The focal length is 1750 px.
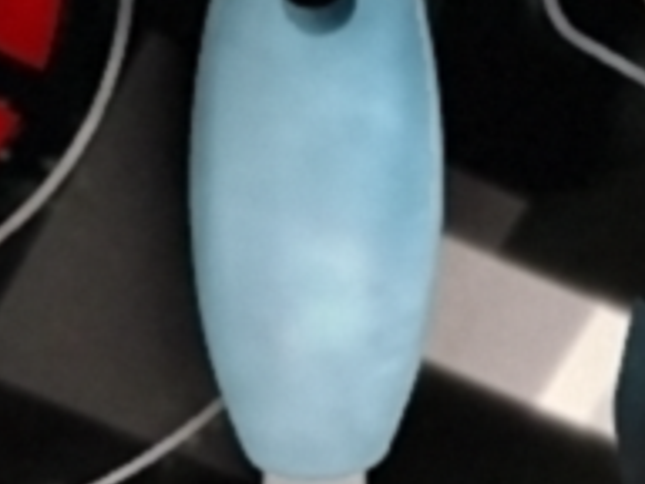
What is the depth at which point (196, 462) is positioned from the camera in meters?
0.152

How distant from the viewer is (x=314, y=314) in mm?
135

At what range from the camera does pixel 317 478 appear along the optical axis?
0.469 feet

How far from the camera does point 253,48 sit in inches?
5.03

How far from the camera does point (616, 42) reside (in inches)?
5.44

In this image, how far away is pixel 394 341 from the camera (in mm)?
137
